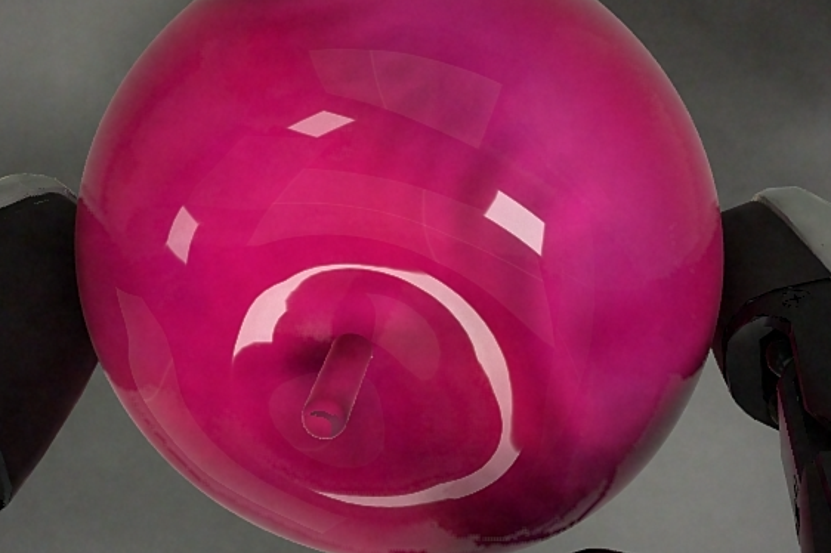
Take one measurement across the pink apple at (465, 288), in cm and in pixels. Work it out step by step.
True span: about 6.8 cm
Edge pixels: (131, 66), (674, 428)
Span in the image = sqrt((674 - 131)^2 + (428 - 66)^2) = 653 px
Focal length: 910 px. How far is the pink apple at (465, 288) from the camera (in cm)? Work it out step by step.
Distance = focal length * true span / span in the image = 910 * 6.8 / 653 = 9.5 cm
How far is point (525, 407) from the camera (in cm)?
9.1
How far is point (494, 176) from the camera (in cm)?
8.2
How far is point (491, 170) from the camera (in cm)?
8.2
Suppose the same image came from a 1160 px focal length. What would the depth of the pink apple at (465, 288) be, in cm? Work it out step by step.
Distance = focal length * true span / span in the image = 1160 * 6.8 / 653 = 12.1 cm
